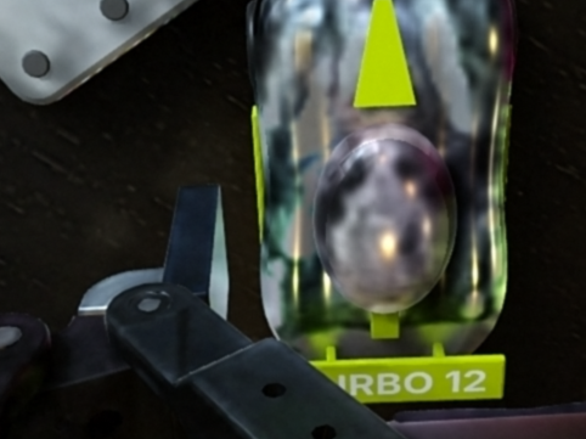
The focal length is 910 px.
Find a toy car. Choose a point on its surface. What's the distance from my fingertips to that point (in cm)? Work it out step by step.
Where the fingertips would meet: pixel (411, 201), depth ≈ 17.6 cm
Toy car: pixel (377, 288), depth ≈ 18.7 cm
Ahead = object depth - fingertip depth = 18.7 - 17.6 = 1.1 cm
Right of the fingertips ≈ -0.6 cm
Down from the fingertips ≈ 1.8 cm
Distance = √(ahead² + right² + down²) = √(1.1² + (-0.6)² + 1.8²) = 2.2 cm
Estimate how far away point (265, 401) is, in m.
0.096
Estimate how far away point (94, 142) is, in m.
0.207
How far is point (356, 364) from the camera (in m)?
0.195
